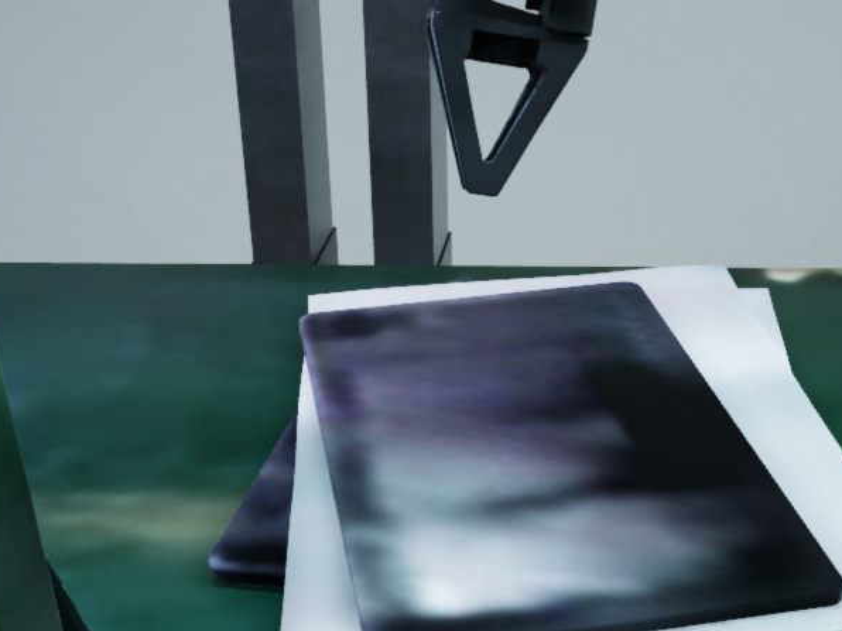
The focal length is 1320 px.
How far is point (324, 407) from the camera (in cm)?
52.3
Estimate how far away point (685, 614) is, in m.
0.410
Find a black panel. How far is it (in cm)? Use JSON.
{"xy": [465, 407], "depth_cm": 52.0}
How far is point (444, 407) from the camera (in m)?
0.520
